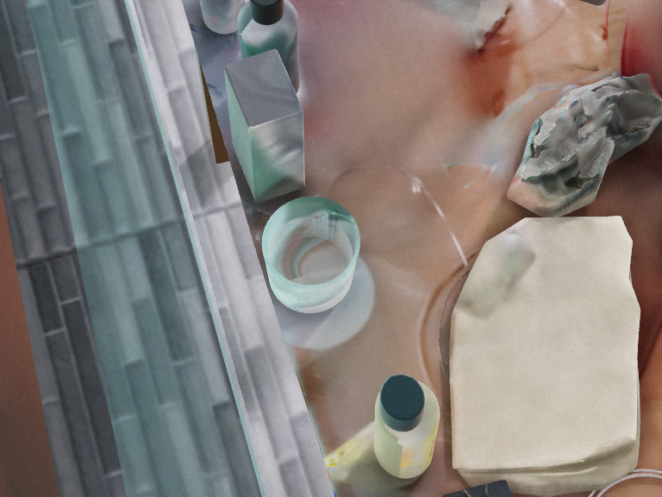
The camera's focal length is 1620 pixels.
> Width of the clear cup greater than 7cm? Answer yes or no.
no
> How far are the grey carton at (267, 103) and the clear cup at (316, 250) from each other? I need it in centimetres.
10.4cm
